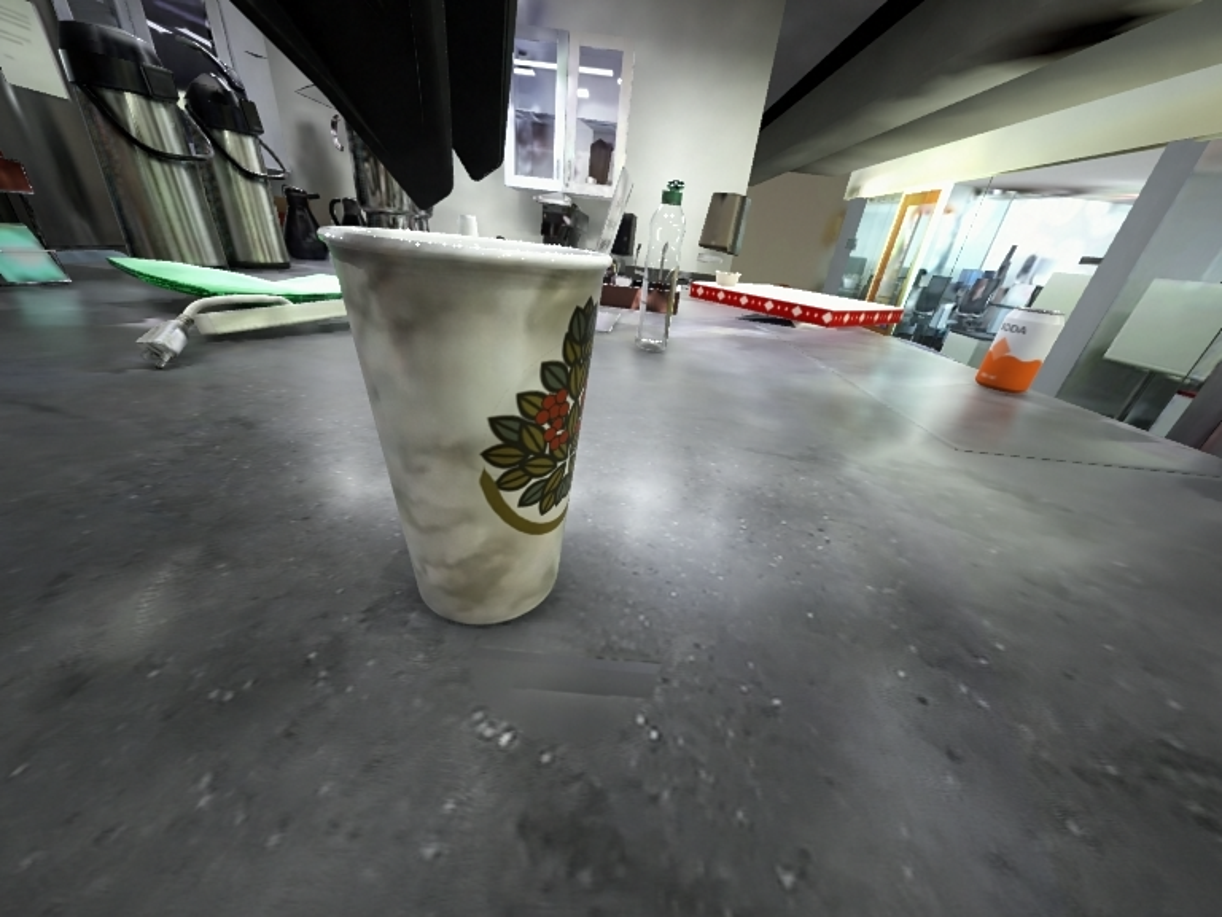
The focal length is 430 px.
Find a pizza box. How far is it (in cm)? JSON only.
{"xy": [788, 303], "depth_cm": 118.6}
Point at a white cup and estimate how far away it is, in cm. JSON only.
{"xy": [470, 401], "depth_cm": 12.8}
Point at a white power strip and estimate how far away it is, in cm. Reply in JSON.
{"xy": [171, 335], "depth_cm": 41.1}
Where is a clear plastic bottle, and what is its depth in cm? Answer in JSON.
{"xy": [665, 249], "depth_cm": 62.0}
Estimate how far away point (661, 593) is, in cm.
21.2
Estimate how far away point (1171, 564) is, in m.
0.281
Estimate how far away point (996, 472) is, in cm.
38.8
